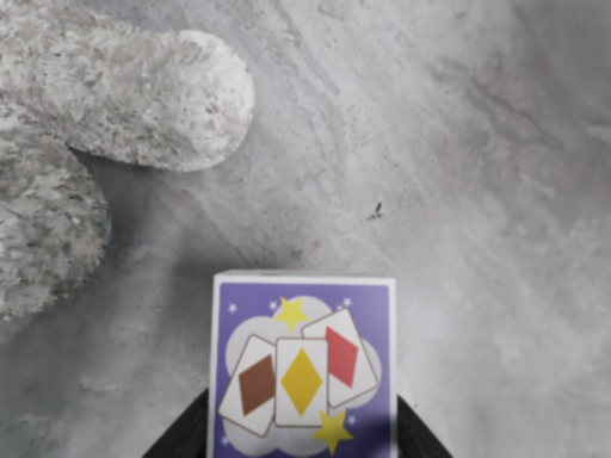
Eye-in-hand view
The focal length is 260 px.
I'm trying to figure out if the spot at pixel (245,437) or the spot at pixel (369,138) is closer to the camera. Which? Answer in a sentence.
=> The spot at pixel (245,437) is closer.
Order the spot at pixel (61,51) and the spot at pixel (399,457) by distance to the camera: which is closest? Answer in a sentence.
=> The spot at pixel (399,457) is closest.
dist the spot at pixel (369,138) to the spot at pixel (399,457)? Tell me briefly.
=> Straight line: 6 in.
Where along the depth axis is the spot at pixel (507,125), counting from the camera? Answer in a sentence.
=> The depth is 6 in.
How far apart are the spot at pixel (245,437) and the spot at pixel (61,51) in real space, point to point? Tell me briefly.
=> Close to 6 in.
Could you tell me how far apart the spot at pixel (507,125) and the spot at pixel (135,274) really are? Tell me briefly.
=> Straight line: 10 in.
